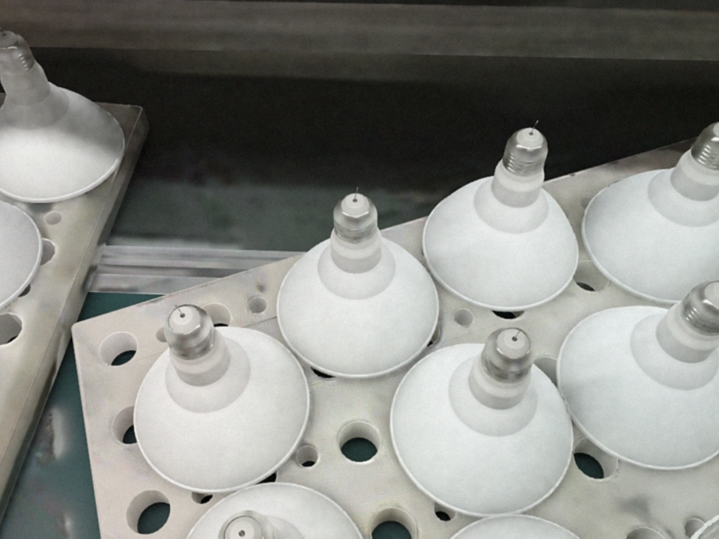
> Of the point at <223, 58> and the point at <562, 438>, which lies nearer to the camera? Answer in a sentence.
Of the point at <223, 58> and the point at <562, 438>, the camera is closer to the point at <562, 438>.
> please estimate depth for the white light bulb at <338, 314>
(in cm) Answer in a sentence.
The white light bulb at <338, 314> is at a depth of 46.5 centimeters.
> distance from camera to the point at <8, 417> (cm)? Answer in a sentence.
From where the picture was taken, the point at <8, 417> is about 47.1 centimeters away.
> How far off is the point at <538, 202> from whoever took this picture (cm)? Answer in a sentence.
The distance from the camera to the point at <538, 202> is 49.0 centimeters.
